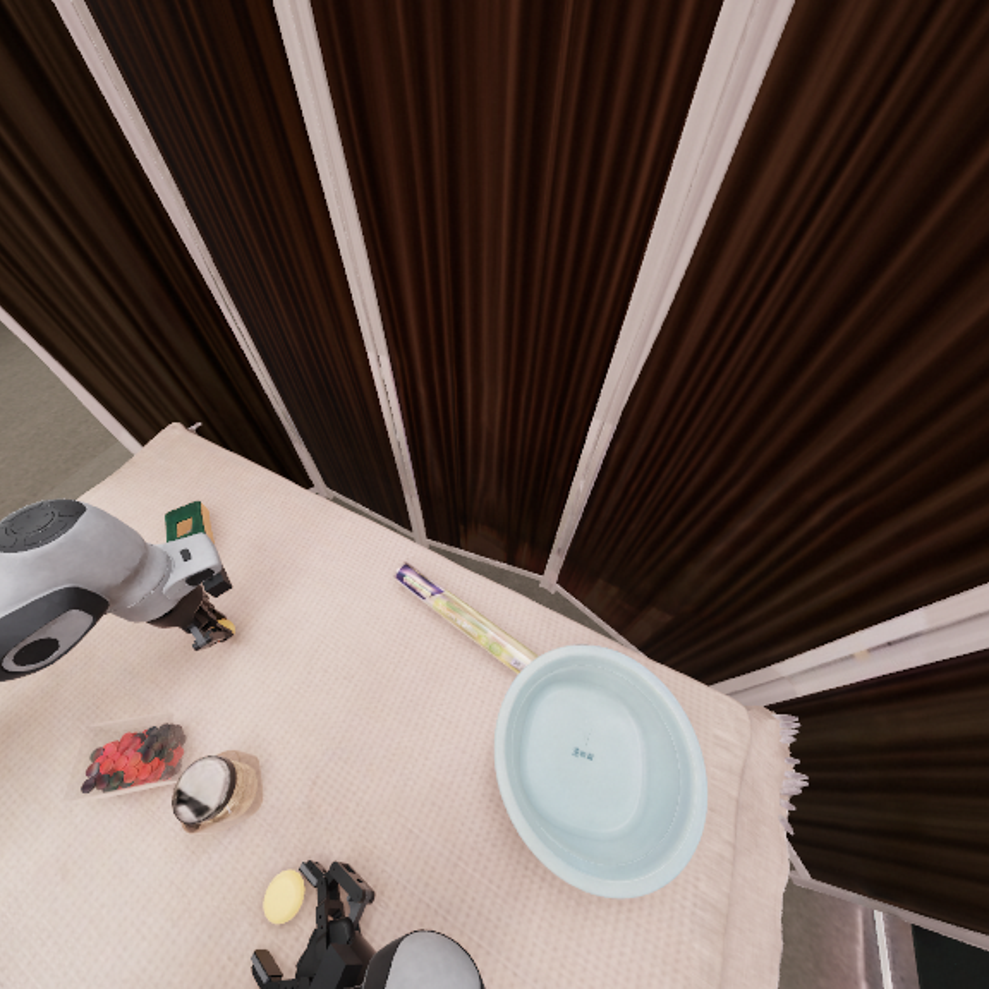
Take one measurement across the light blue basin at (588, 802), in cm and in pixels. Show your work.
Physical size ≈ 25.2 cm
Opposite edges: (510, 817), (691, 726)
Size in pixels = √((691 − 510)² + (817 − 726)²) = 203 px
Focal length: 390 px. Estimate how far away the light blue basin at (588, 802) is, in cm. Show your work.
Distance from the camera = focal length × physical size ÷ size in pixels = 390 × 25.2 ÷ 203 = 48.4 cm
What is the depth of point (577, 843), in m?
0.489
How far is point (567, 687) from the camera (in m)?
0.613
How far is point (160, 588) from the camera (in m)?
0.484
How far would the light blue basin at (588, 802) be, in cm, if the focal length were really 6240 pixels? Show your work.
Distance from the camera = focal length × physical size ÷ size in pixels = 6240 × 25.2 ÷ 203 = 774.6 cm
